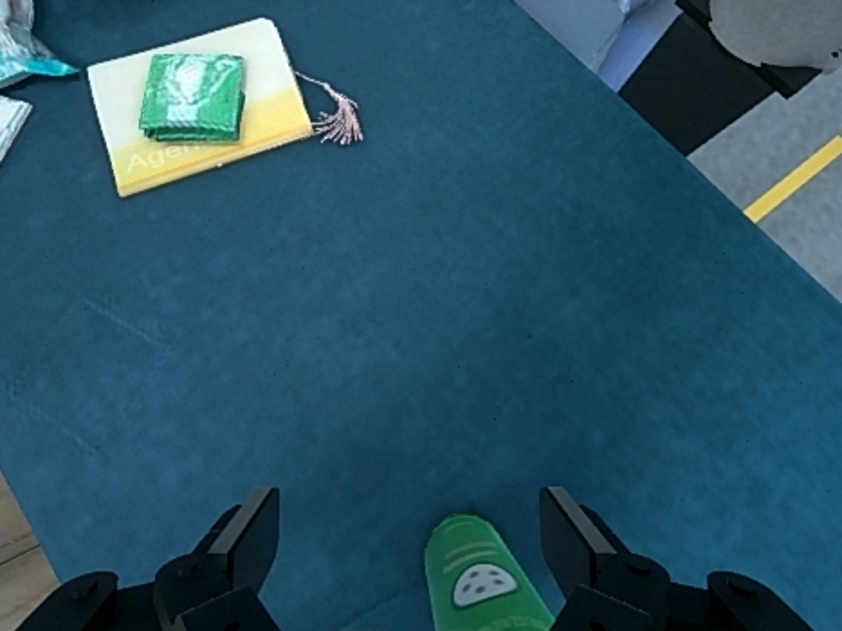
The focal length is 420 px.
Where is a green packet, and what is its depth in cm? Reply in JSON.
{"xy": [210, 94], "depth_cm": 42.8}
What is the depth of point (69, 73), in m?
0.46
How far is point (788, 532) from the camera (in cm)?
35.8
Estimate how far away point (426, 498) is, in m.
0.36
